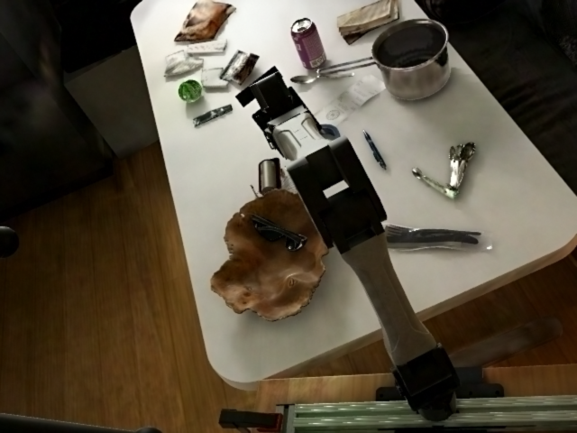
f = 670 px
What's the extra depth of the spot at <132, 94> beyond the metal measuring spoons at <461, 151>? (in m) 1.39 m
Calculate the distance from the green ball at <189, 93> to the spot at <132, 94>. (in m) 1.09 m
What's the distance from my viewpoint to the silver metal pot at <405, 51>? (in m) 1.60 m
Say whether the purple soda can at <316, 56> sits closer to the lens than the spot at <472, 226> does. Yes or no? no
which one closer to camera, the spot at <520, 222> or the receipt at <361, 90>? the spot at <520, 222>
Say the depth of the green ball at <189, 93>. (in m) 1.77 m
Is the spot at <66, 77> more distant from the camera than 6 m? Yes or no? no
